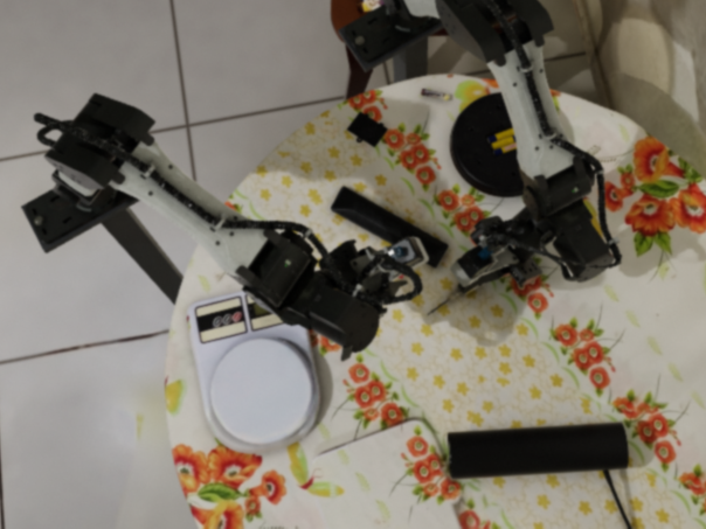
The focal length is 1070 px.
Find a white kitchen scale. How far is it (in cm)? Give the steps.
Location: (271, 381)
Opposite edges: (199, 382), (313, 359)
Size in pixels = √((313 − 199)² + (382 − 359)²) = 116 px
Actual size ≈ 15.6 cm
Depth = focal length × actual size / size in pixels = 1070 × 15.6 / 116 = 143.9 cm
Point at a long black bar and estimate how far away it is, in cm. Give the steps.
Location: (400, 228)
Opposite edges: (336, 197), (442, 257)
Size in pixels = √((442 − 336)² + (257 − 197)²) = 122 px
Actual size ≈ 17.7 cm
Depth = focal length × actual size / size in pixels = 1070 × 17.7 / 122 = 155.2 cm
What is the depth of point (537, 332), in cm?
147.5
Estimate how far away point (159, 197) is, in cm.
115.1
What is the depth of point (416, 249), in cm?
128.7
